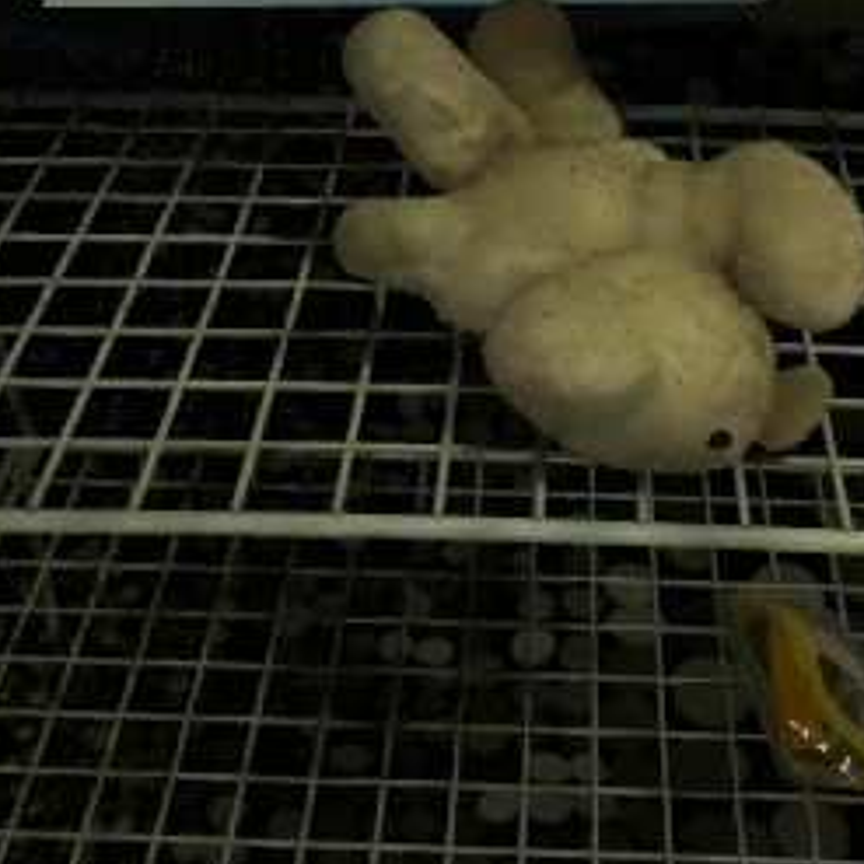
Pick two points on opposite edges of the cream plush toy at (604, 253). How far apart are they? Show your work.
Actual size ≈ 15.4 cm
Opposite edges: (367, 111), (831, 390)
Size in the image = √((831 − 367)² + (390 − 111)²) = 541 px
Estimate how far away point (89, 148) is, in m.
1.184
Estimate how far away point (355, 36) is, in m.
0.397
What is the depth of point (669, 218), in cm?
38.2
